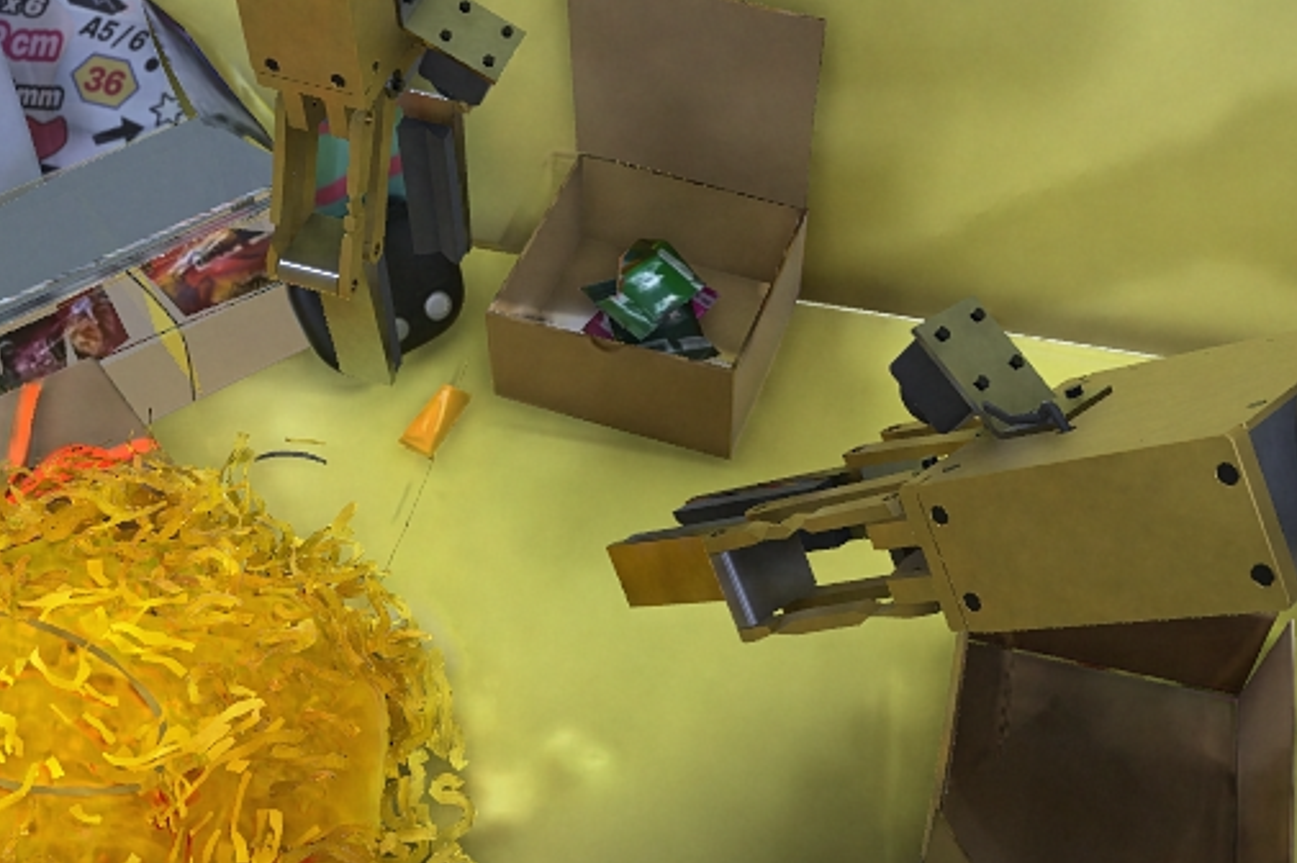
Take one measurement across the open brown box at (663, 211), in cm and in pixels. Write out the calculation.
Actual size ≈ 11.4 cm
Endpoints: (560, 188), (803, 243)
Size in pixels = √((803 - 560)² + (243 - 188)²) = 249 px
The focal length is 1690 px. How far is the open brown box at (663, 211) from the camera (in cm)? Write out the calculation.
Depth = focal length × actual size / size in pixels = 1690 × 11.4 / 249 = 77.4 cm
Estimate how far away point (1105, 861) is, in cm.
60.5
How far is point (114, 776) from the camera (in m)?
0.538
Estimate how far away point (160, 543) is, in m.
0.612
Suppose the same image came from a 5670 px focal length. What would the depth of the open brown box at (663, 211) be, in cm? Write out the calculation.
Depth = focal length × actual size / size in pixels = 5670 × 11.4 / 249 = 259.6 cm
